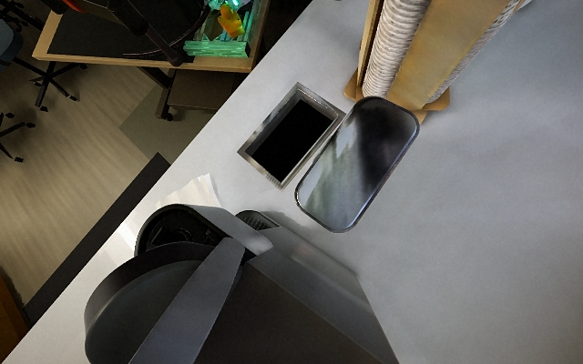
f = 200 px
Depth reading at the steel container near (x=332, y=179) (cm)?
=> 32.2 centimeters
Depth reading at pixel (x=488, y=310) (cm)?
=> 42.5 centimeters
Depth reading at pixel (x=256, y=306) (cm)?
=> 20.1 centimeters
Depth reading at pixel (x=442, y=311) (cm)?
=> 43.9 centimeters
